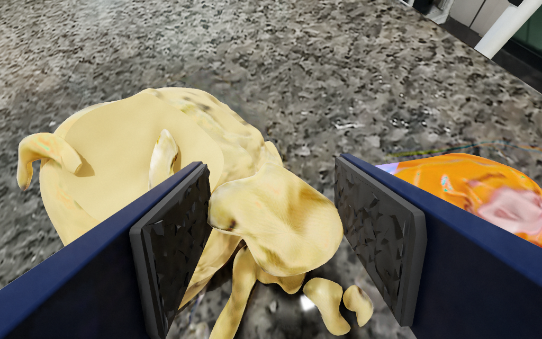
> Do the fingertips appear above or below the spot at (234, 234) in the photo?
above
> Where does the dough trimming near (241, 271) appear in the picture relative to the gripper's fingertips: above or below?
below
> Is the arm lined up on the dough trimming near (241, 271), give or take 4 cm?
no
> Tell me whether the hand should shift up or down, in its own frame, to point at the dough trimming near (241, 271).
down
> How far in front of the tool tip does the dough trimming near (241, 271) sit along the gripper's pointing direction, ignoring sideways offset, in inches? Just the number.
1.7
